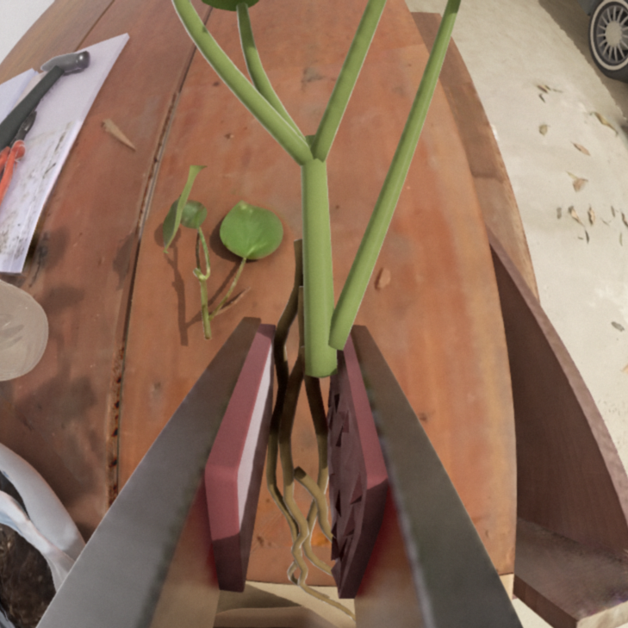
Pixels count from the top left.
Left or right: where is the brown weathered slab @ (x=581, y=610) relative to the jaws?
right
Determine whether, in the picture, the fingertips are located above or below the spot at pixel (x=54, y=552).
above
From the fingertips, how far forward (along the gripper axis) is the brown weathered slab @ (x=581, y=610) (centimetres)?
roughly 2.7 centimetres
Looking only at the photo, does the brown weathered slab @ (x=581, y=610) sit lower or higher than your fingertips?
lower
